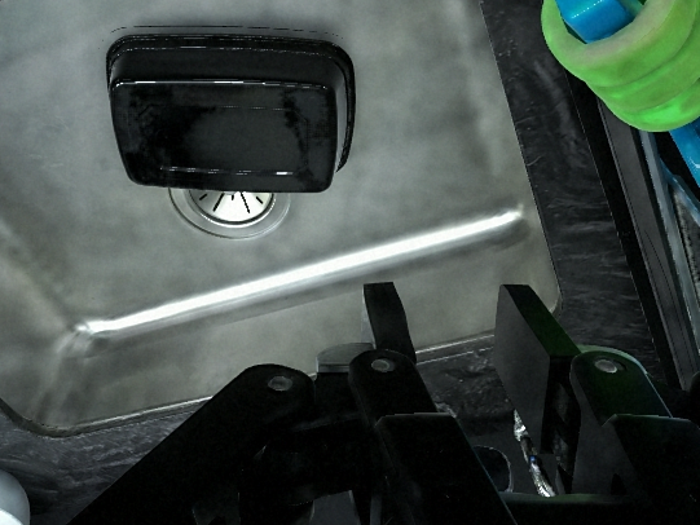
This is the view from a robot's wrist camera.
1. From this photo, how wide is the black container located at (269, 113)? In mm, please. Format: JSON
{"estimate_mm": 133}
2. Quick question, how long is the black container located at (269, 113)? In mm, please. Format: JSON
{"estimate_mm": 203}
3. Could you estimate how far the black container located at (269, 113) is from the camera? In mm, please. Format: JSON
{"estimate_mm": 562}
